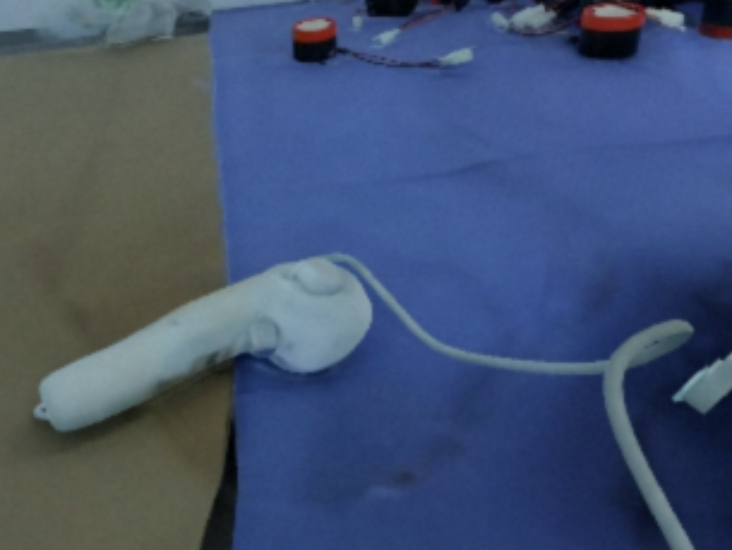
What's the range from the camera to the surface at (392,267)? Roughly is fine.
0.45m
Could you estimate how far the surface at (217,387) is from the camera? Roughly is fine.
0.35m
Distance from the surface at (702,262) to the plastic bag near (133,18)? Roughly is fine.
0.68m
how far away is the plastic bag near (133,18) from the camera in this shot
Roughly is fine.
0.79m
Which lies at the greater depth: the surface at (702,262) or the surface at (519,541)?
the surface at (702,262)
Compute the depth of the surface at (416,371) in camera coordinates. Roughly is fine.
0.38m
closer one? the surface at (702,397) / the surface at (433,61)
the surface at (702,397)
